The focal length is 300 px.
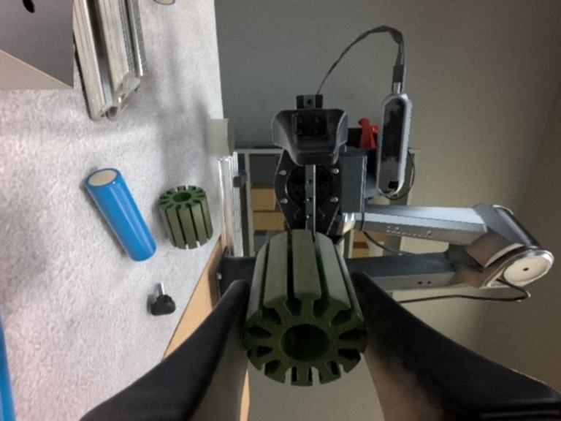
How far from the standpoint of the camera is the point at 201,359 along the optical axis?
0.071m

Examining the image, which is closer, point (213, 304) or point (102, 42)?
point (102, 42)

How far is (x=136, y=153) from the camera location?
214 millimetres

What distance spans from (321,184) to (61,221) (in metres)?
0.179

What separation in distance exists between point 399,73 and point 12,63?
240 millimetres

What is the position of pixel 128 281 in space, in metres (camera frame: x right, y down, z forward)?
(-0.106, 0.050, 0.206)

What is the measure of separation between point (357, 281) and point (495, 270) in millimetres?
361

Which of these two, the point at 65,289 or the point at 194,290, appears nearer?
the point at 65,289

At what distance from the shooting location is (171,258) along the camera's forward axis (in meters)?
0.280

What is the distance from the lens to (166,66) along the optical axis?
267 millimetres

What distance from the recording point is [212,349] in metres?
0.076

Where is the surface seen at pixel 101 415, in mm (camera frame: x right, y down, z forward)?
(-32, 37, 54)

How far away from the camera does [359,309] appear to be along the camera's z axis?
94 mm

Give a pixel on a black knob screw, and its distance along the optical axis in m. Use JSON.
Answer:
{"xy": [169, 307], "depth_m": 0.234}

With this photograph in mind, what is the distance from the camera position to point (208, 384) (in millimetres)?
64

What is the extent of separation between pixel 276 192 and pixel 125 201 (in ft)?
0.395

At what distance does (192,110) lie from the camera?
1.098 feet

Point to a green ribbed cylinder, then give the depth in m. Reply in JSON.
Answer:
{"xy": [314, 304], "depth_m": 0.096}

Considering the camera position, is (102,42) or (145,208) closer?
(102,42)
